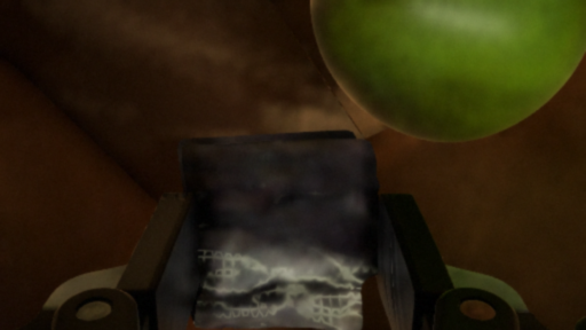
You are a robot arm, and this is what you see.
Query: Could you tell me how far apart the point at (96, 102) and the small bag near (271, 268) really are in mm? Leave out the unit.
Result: 96
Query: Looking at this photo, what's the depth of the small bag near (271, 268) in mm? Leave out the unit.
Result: 130
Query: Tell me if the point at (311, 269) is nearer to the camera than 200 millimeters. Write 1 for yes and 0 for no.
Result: 1
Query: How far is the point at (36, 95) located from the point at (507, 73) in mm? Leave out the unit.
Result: 141
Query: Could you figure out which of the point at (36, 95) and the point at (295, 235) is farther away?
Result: point at (36, 95)
